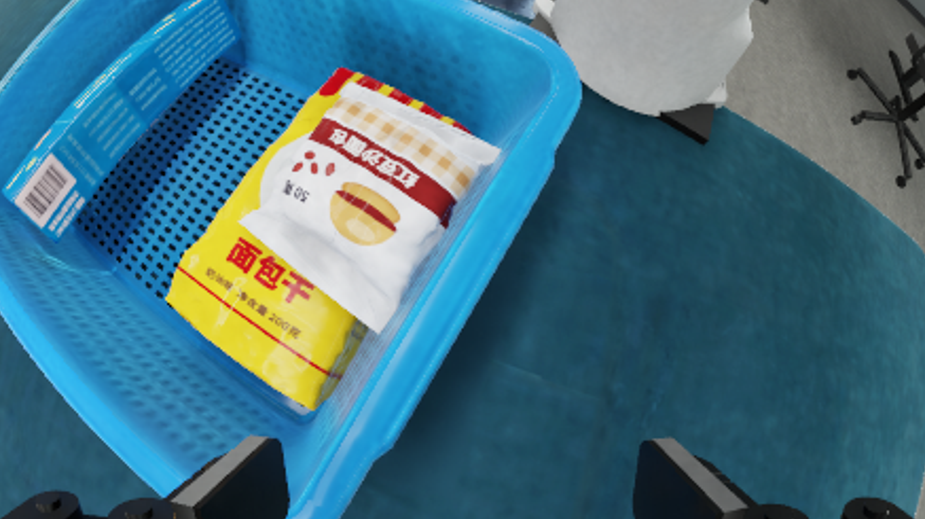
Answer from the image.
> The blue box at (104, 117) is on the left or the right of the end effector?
left
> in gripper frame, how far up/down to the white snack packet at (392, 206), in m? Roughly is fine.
up: 0.07
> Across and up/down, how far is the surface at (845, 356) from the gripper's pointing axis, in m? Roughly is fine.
right: 0.33; down: 0.03
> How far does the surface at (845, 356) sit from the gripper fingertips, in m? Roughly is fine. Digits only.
0.38
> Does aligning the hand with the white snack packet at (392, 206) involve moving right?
No.
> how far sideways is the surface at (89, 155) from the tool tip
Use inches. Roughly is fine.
left: 9
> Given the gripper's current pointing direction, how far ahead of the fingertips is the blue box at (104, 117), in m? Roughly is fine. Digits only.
0.11
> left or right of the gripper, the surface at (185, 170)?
left
